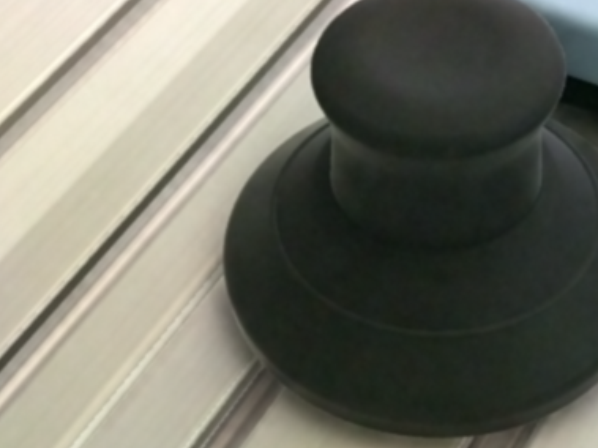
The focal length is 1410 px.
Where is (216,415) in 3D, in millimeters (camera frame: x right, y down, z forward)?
(-14, 33, 245)

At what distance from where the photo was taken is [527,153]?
0.225 meters

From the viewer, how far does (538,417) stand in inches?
9.30

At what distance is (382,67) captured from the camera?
0.220 metres

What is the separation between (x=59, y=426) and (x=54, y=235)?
0.045m

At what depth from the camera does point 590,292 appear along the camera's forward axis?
0.237 metres

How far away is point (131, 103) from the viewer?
298 millimetres

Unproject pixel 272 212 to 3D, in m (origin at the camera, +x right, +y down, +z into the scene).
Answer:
(-0.005, -0.002, 0.251)

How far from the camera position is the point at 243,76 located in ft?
0.990

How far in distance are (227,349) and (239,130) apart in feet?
0.231

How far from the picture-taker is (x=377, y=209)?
9.02 inches

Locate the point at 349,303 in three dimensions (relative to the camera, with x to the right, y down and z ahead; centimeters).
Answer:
(0.8, 1.3, 23.5)

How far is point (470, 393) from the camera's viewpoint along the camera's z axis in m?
0.230

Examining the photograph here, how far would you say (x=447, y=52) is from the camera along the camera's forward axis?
22.3 centimetres
